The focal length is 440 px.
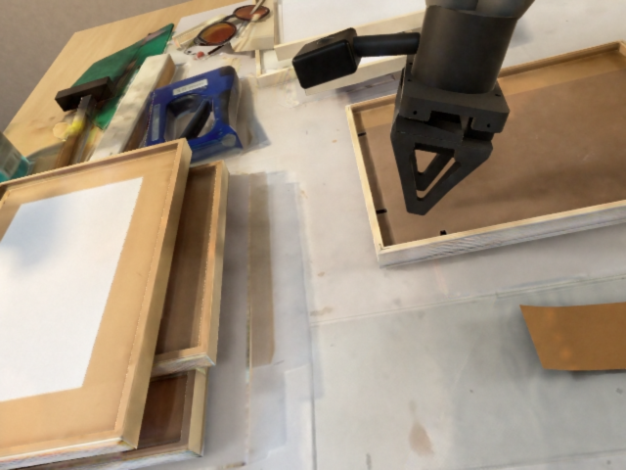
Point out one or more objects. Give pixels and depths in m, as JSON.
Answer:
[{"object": "orange-brown paper strip", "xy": [592, 333], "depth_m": 0.297}, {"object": "brown hammer", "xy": [68, 100], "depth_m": 0.695}, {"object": "blue staple gun", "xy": [161, 127], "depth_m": 0.560}]

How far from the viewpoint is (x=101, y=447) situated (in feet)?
0.89

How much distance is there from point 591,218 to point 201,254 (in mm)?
323

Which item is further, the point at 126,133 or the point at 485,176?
the point at 126,133

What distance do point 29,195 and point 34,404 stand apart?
26.6 centimetres

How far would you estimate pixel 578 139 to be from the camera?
40.5cm

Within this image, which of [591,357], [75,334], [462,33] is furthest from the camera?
[75,334]

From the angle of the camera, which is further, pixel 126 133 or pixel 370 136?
pixel 126 133

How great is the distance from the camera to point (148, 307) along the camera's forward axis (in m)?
0.33

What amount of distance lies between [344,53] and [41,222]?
34.9 cm

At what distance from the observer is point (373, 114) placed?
1.649 feet

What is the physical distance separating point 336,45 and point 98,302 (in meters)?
0.27

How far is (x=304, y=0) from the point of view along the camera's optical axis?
624 mm

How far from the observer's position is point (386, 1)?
1.870 ft

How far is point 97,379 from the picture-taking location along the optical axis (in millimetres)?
305

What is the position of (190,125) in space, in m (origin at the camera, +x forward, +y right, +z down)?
(0.558, -0.157, -0.139)

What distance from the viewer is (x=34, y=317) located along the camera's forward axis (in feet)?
1.17

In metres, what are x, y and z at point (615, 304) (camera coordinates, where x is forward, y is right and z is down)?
(0.307, 0.213, 0.048)
